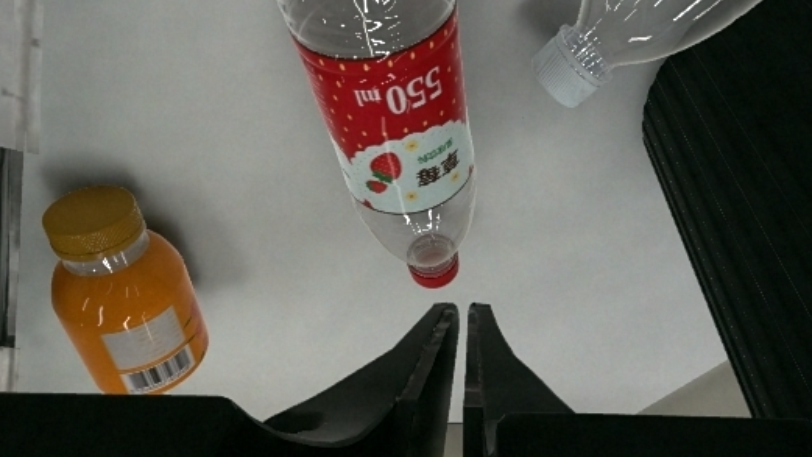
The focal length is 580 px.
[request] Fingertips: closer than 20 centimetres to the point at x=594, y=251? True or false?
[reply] False
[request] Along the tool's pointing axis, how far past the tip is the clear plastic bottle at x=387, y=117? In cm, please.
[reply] 9.2 centimetres
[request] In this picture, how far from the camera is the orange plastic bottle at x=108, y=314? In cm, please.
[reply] 29.1 centimetres
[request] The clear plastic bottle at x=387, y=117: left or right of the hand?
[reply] Left
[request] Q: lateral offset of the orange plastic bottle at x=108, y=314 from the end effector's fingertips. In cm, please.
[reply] 18.6 centimetres to the left
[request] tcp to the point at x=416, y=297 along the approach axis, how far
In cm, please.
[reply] 18.0 centimetres
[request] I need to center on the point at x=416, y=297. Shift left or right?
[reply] Left
